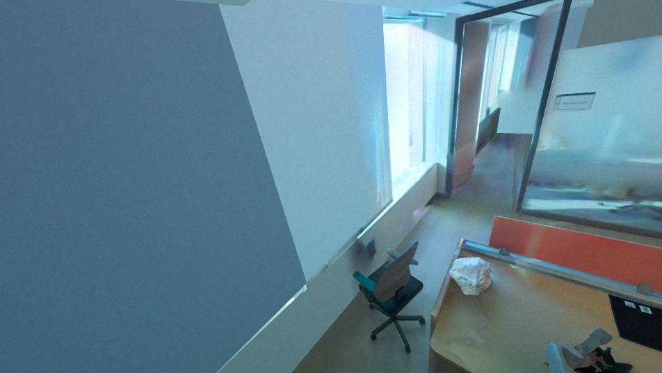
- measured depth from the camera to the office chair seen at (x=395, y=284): 173 centimeters
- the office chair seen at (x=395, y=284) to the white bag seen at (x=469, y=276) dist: 52 centimeters
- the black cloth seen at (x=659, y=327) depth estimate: 118 centimeters
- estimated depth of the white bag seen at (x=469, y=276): 154 centimeters
